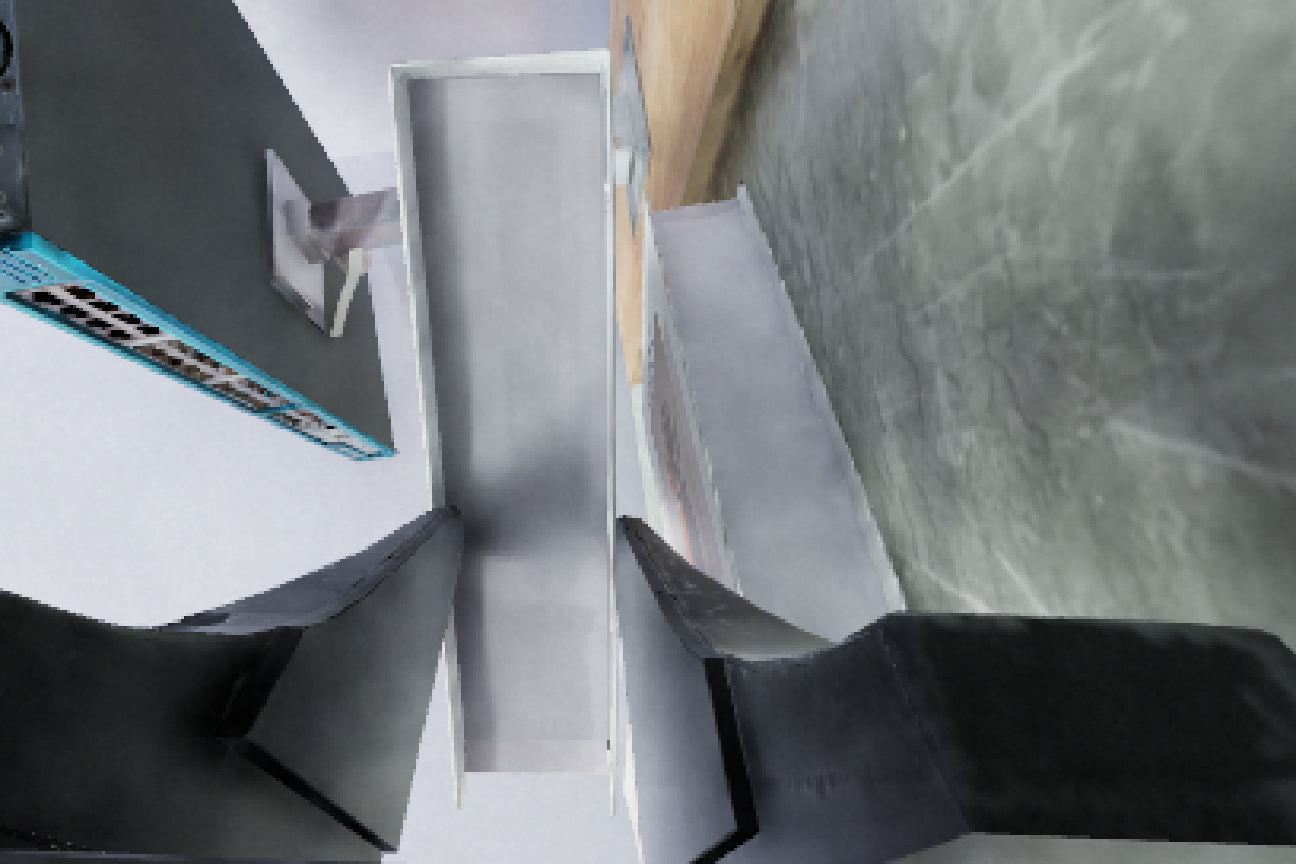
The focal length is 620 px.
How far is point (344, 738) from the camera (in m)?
0.080
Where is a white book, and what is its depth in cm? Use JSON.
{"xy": [535, 131], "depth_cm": 12.0}
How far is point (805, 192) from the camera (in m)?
0.206
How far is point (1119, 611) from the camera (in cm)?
10.6
